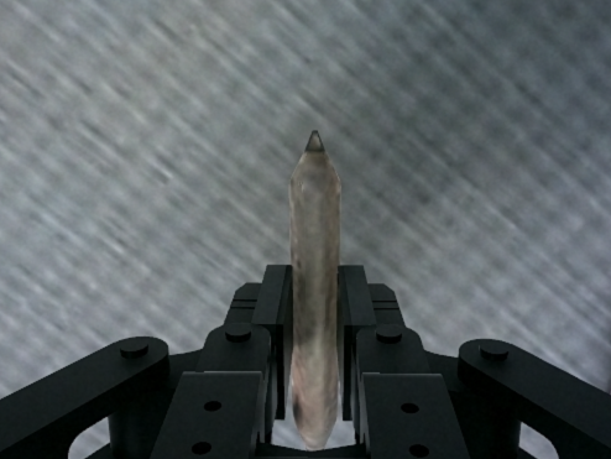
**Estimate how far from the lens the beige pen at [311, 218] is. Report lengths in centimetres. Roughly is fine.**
14 centimeters.

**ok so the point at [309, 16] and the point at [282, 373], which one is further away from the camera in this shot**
The point at [309, 16].

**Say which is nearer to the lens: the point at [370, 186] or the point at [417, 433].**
The point at [417, 433].

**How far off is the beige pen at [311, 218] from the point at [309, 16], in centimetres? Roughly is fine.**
8 centimeters.

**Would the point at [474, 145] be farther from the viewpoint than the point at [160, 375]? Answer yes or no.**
Yes.

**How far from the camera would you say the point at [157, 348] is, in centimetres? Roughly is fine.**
11 centimeters.

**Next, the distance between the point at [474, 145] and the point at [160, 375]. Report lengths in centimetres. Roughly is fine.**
13 centimeters.

